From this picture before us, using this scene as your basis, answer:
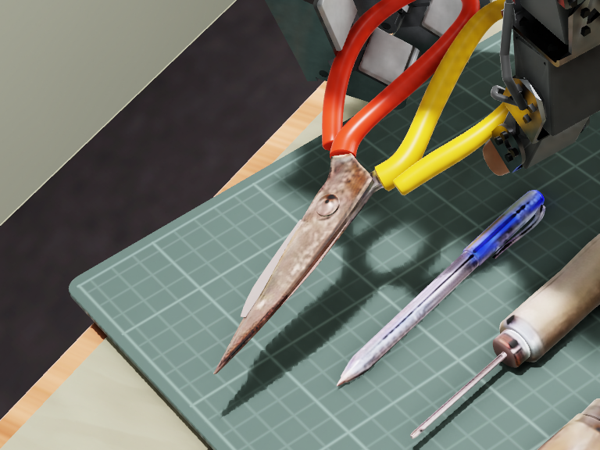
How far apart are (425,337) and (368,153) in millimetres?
135

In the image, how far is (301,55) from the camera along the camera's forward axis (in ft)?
2.78

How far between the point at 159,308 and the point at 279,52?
1.44 m

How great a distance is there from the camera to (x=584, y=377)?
0.77 m

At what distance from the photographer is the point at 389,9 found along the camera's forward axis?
846mm

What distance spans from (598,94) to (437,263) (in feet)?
0.47

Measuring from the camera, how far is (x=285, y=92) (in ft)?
7.22

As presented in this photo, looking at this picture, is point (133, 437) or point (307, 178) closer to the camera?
point (133, 437)

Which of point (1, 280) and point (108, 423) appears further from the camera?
point (1, 280)

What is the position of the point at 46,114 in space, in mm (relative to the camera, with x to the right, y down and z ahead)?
(-301, -131, 2114)

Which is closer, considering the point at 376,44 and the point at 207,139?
the point at 376,44

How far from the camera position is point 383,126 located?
3.015ft

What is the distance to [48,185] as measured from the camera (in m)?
2.14

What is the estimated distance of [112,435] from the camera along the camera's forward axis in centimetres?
80.0

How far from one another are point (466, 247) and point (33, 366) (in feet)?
3.77

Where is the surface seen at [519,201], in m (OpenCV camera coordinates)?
(0.105, -0.011, 0.849)

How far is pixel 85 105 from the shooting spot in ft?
7.12
